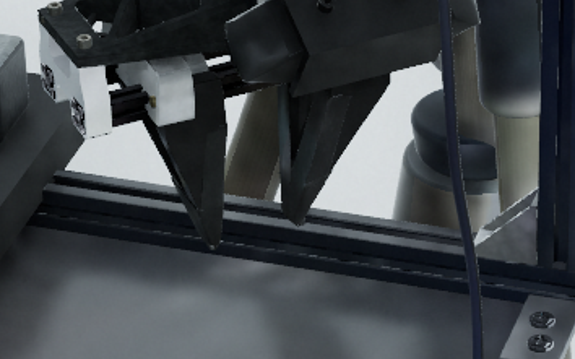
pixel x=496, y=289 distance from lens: 1.35 m
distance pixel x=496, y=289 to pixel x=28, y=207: 0.21 m
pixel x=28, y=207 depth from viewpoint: 1.39 m
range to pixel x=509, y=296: 1.35 m
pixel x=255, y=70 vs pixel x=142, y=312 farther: pixel x=142, y=312
